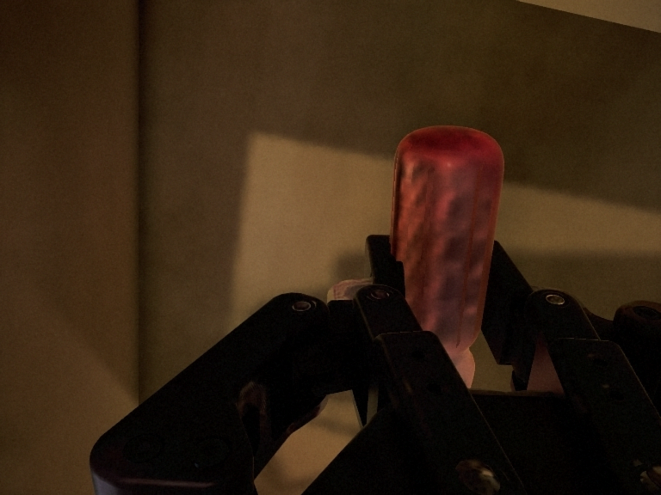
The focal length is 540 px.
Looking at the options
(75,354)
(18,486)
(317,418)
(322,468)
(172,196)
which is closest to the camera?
(18,486)

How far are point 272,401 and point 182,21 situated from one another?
4.73 inches

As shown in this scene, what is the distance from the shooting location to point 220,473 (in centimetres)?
7.6

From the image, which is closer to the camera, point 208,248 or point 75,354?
point 75,354

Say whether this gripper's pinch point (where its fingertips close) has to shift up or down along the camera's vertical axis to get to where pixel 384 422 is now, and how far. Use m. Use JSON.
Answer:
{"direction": "down", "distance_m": 0.024}

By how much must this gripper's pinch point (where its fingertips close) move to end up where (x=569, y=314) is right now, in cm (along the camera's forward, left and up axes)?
(-5.2, -2.1, -0.9)

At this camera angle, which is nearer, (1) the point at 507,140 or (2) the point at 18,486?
(2) the point at 18,486

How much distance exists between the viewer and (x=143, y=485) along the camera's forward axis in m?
0.075

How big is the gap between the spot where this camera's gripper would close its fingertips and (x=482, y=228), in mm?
34

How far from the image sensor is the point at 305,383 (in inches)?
4.69

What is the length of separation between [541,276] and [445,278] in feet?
0.301

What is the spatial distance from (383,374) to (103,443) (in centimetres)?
4.6

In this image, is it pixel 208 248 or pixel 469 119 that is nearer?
pixel 469 119

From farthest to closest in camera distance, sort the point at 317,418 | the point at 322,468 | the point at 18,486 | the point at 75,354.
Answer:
the point at 322,468, the point at 317,418, the point at 75,354, the point at 18,486

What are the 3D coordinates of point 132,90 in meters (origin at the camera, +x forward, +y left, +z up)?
(0.175, 0.064, 0.051)

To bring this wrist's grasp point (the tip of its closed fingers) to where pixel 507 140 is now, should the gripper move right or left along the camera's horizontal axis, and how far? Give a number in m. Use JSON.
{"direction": "right", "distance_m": 0.030}

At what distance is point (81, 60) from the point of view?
0.135m

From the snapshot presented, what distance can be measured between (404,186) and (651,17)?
0.070m

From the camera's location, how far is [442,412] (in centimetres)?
8.1

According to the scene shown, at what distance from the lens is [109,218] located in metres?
0.176

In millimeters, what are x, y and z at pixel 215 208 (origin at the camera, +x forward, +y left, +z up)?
(204, 43, 15)

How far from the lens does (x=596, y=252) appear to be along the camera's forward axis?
0.685 ft

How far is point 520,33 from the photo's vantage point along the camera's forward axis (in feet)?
0.550

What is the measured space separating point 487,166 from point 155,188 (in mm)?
124

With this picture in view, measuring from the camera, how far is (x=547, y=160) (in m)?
0.189

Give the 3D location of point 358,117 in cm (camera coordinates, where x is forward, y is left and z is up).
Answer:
(18.3, -0.9, 4.4)

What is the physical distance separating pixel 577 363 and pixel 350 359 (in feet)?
0.155
